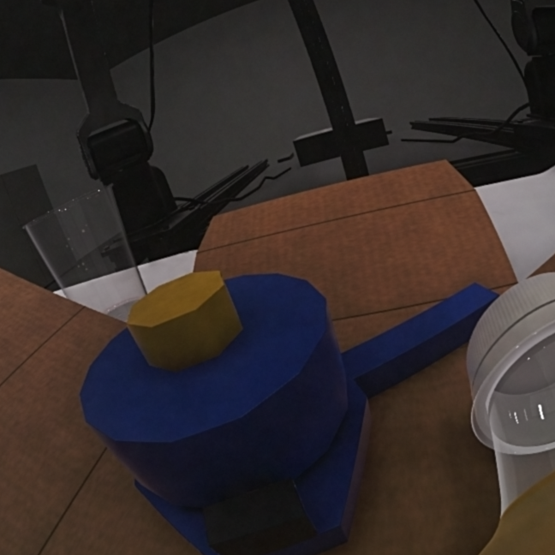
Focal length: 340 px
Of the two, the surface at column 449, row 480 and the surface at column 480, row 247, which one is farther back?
the surface at column 480, row 247
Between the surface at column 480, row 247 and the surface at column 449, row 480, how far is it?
around 4 inches
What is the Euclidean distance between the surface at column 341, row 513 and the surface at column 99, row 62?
around 19 inches
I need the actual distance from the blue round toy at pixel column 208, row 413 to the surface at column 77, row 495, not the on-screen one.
around 3 inches
